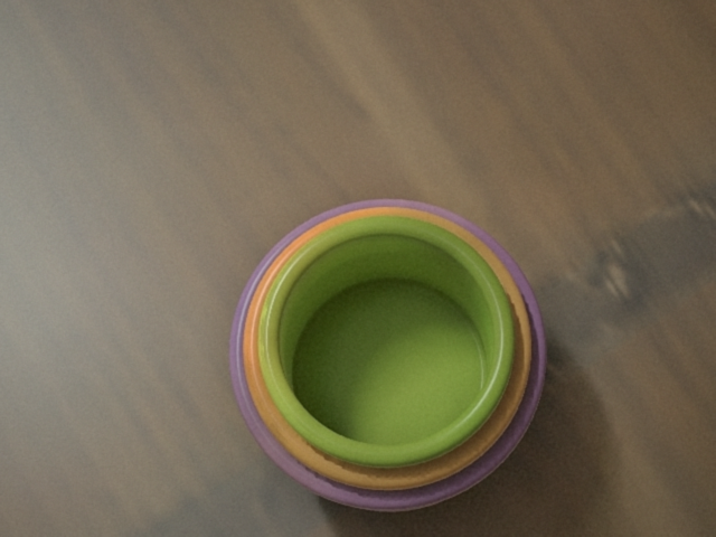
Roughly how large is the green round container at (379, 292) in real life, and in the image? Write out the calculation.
Actual size ≈ 5.0 cm
Edge pixels: (257, 341), (514, 341)
Size in pixels = 514 - 257 = 257 px
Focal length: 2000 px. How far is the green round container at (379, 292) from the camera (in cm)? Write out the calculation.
Distance = focal length * actual size / size in pixels = 2000 * 5.0 / 257 = 38.9 cm
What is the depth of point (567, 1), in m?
0.453
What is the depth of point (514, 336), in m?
0.387
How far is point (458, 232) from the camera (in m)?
0.398
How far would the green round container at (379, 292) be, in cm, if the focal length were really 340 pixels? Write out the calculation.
Distance = focal length * actual size / size in pixels = 340 * 5.0 / 257 = 6.6 cm
